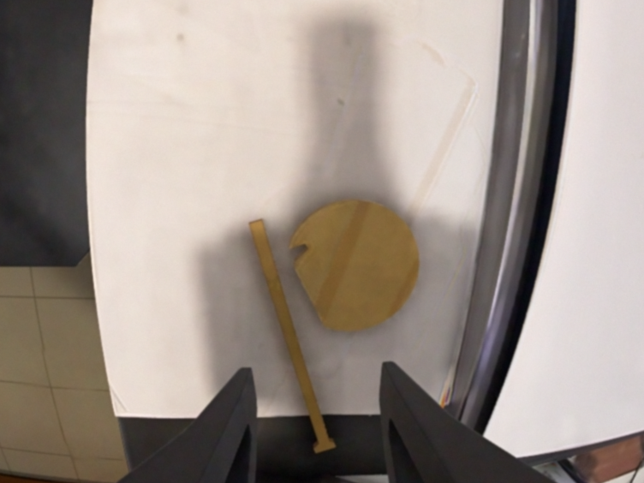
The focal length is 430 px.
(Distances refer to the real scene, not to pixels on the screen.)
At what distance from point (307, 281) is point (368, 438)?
93mm

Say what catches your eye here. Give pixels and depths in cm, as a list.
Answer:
- white paper sheet (600, 315): 16.2 cm
- thin wooden stick (258, 232): 15.5 cm

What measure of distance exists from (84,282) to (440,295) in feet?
3.159

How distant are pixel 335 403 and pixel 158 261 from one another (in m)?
0.099

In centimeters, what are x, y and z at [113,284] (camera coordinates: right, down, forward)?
(-8.1, 1.6, 15.3)

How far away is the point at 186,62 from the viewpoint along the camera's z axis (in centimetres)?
13.9

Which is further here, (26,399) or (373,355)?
(26,399)

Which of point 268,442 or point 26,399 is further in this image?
point 26,399

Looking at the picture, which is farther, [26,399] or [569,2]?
[26,399]

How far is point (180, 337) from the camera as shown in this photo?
0.536 ft

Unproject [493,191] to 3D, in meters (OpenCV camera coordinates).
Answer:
(0.071, -0.022, 0.169)

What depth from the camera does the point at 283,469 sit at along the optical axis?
19.3 centimetres

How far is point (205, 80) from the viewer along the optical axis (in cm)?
14.2

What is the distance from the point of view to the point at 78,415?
99.4 centimetres

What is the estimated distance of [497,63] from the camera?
0.160 metres

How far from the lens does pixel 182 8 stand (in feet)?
0.439

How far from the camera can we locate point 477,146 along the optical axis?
0.167 metres

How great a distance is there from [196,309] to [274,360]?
3.9cm
